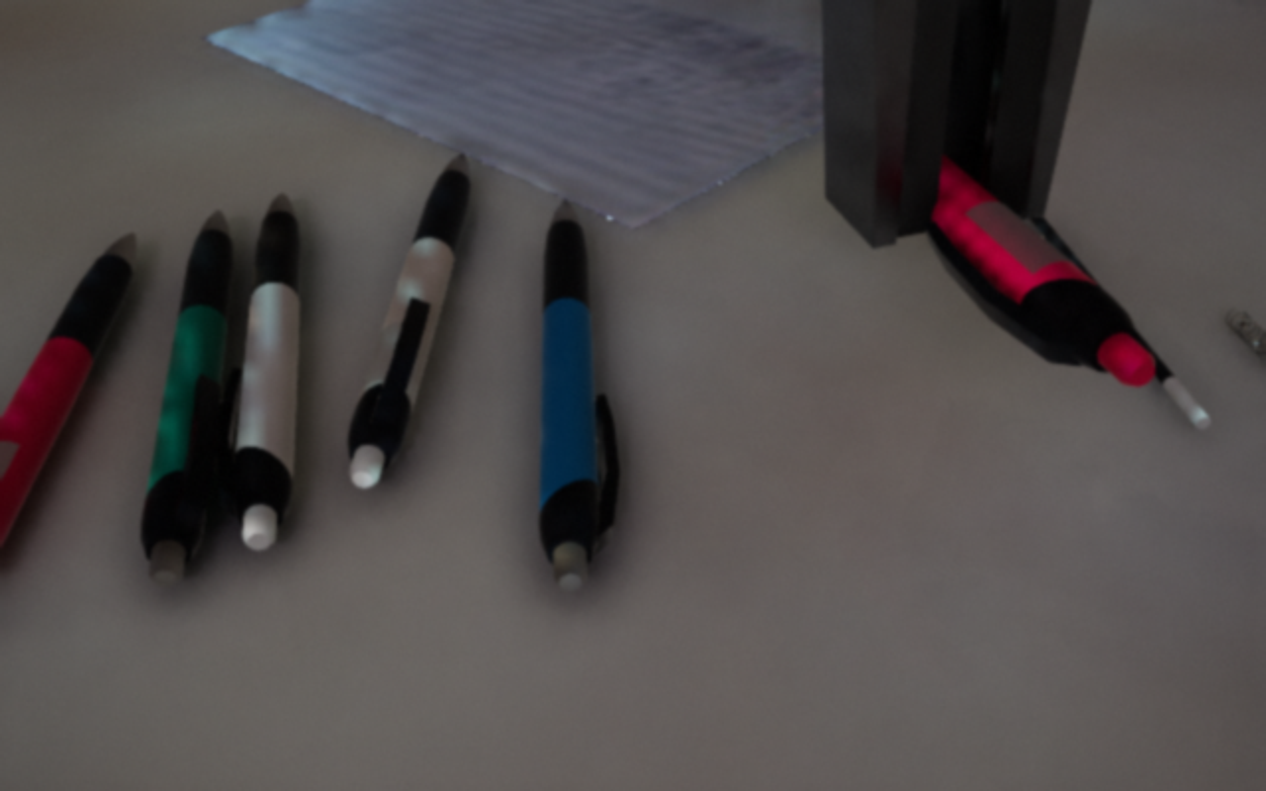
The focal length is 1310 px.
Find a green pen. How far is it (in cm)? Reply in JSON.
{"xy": [192, 356], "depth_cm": 27.7}
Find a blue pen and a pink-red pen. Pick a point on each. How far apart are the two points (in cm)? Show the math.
Blue pen: at (576, 523), depth ~ 23.0 cm
Pink-red pen: at (22, 422), depth ~ 26.1 cm
Difference across the image ~ 11.3 cm
Depth difference = 26.1 - 23.0 = 3.1 cm
Distance = sqrt(difference across the image**2 + depth difference**2) = sqrt(11.3**2 + 3.1**2) = 11.7 cm
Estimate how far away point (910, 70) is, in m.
0.212
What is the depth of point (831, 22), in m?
0.222
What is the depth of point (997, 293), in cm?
20.9
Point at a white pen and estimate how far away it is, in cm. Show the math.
Pixel: (279, 267)
Edge pixels: (231, 369), (296, 373)
Span in the image = sqrt((296 - 231)**2 + (373 - 369)**2) = 65 px
Physical span ~ 1.4 cm
Depth = focal length * physical span / span in the image = 1310 * 1.4 / 65 = 28.2 cm
